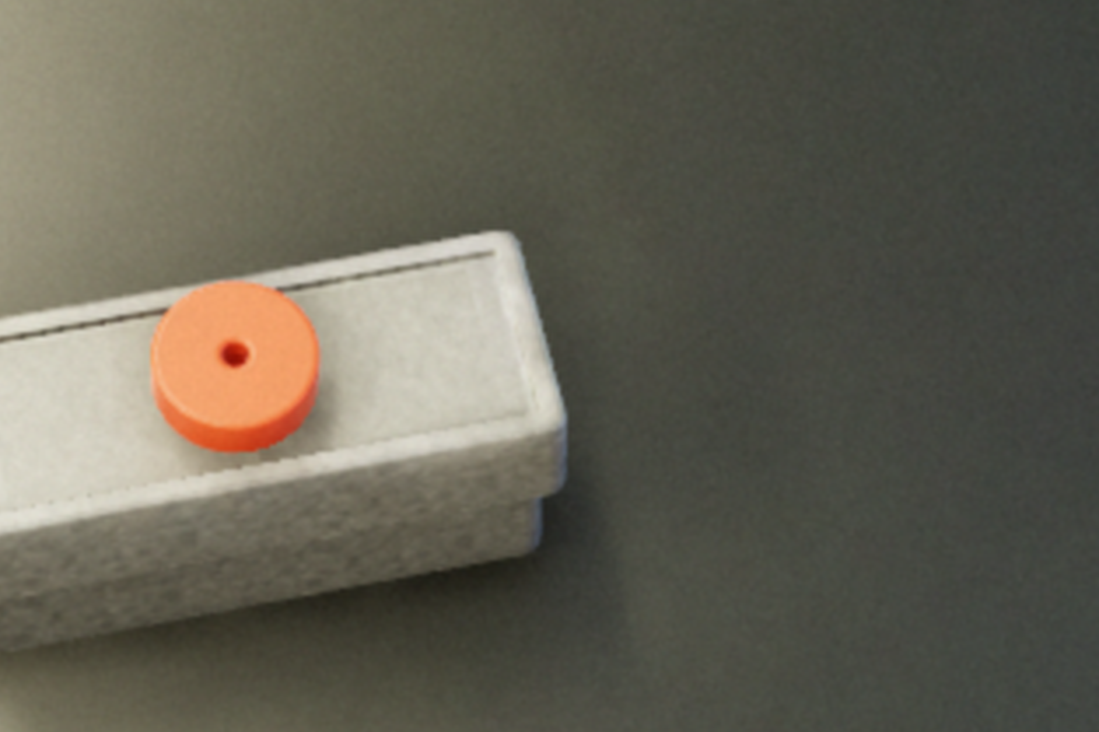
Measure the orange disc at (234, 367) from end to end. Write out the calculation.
Real size ≈ 3.6 cm
Opposite edges: (234, 280), (234, 451)
Apparent size = 451 - 280 = 171 px
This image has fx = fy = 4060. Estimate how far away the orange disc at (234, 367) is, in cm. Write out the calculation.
Distance = focal length · real size / apparent size = 4060 · 3.6 / 171 = 85.5 cm
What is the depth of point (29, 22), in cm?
93.0
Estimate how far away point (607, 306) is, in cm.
90.6
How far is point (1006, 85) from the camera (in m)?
0.945
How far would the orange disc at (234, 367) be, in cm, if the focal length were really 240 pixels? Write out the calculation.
Distance = focal length · real size / apparent size = 240 · 3.6 / 171 = 5.1 cm
